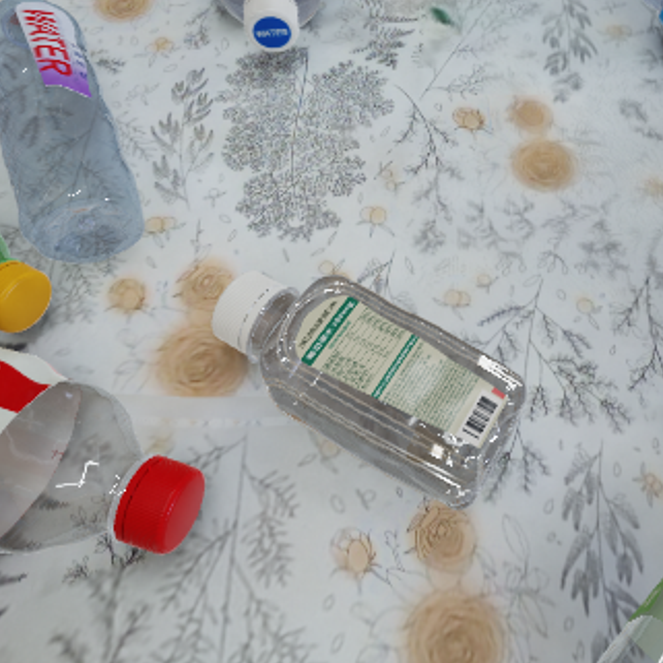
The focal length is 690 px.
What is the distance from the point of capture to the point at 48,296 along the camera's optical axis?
1.144 feet

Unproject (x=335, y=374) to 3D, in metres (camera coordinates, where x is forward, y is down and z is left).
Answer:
(0.273, 0.016, -0.004)

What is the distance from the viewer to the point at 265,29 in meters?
0.405

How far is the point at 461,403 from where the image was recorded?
0.858ft

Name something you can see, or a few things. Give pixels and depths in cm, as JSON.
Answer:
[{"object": "clear rectangular bottle", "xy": [465, 399], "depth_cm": 26.2}]

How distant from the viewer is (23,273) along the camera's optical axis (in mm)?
331

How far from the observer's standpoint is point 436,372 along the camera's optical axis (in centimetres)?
26.9

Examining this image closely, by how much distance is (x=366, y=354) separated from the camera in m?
0.275

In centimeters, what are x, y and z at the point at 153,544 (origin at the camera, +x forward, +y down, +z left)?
(27.6, 7.9, 6.3)

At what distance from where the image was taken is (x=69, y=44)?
0.394 m

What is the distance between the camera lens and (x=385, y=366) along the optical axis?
271 mm
